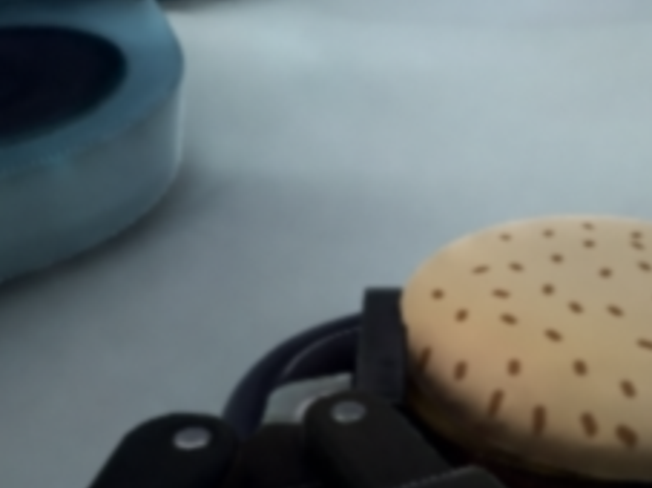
What's the depth to point (570, 248)? Roughly is fine. -> about 0.16m
What's the depth to point (426, 354)? Roughly is fine. -> about 0.14m
What's the depth to point (357, 285)? Roughly is fine. -> about 0.29m
What's the depth to point (547, 139)? Roughly is fine. -> about 0.34m
